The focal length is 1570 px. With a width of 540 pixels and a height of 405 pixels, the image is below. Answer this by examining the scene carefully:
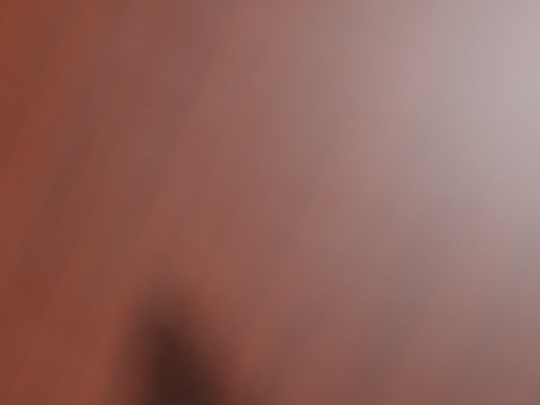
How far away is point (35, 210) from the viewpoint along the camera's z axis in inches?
8.98

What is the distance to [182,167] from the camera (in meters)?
0.220

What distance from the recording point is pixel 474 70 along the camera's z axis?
0.205m

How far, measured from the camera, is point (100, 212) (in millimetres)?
225

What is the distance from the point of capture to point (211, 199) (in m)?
0.219

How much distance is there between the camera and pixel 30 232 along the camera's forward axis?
22.9cm

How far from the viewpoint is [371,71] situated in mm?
210

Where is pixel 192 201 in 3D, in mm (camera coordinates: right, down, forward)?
(-11, 0, 220)

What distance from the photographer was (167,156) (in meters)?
0.220

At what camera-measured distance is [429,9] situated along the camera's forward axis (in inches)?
8.13
